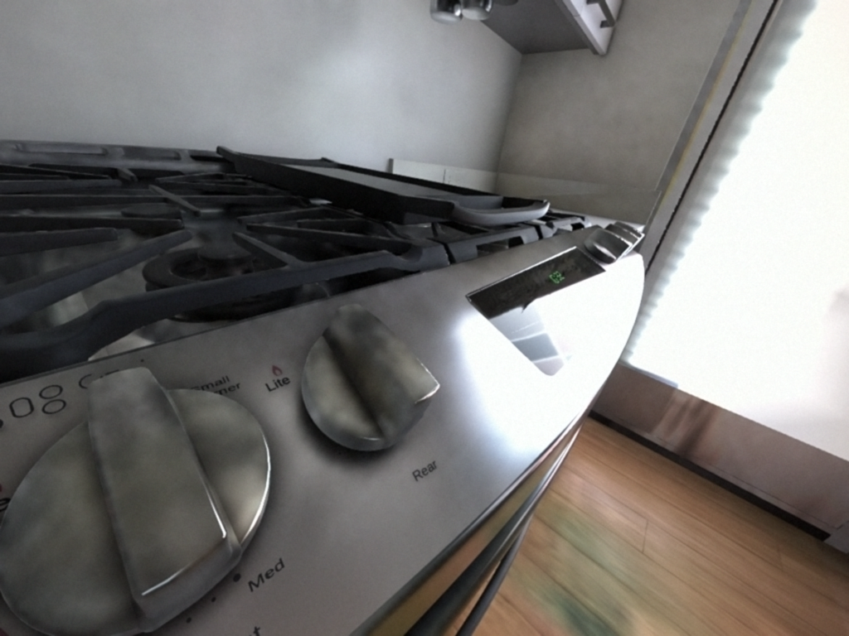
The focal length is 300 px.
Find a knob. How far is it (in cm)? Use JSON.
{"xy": [608, 252], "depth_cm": 43.4}
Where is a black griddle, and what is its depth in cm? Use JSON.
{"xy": [351, 185], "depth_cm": 32.8}
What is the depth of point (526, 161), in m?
1.298
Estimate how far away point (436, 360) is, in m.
0.165
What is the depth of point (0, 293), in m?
0.113
